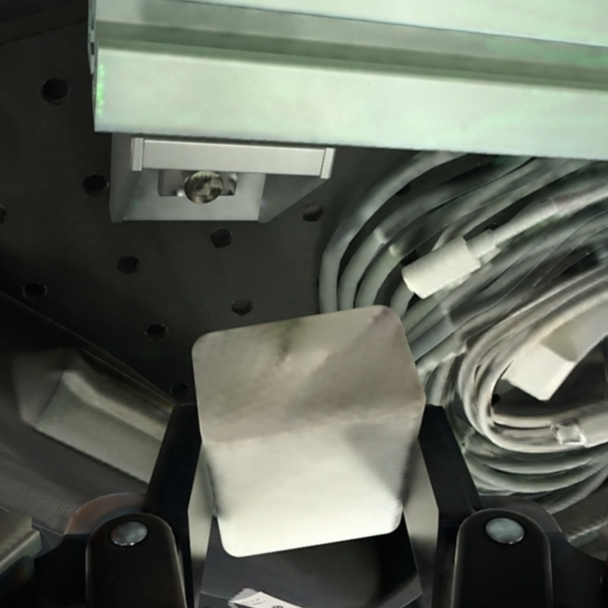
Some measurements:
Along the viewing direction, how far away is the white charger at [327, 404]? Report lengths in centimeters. 13.1 cm
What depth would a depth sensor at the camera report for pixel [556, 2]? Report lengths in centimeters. 14.6 cm
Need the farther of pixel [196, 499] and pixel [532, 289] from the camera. Pixel [532, 289]
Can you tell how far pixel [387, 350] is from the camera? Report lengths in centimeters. 13.7 cm
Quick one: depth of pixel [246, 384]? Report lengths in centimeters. 13.3 cm
